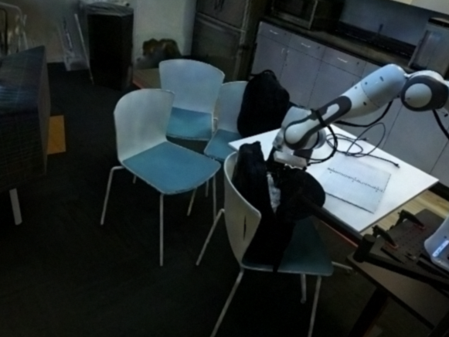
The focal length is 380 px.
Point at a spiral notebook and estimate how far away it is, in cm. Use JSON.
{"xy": [372, 181], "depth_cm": 180.1}
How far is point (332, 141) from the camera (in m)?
2.107
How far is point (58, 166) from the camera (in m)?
2.762
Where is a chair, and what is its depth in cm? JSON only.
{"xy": [143, 148], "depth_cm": 225.4}
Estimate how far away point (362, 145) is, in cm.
211.5
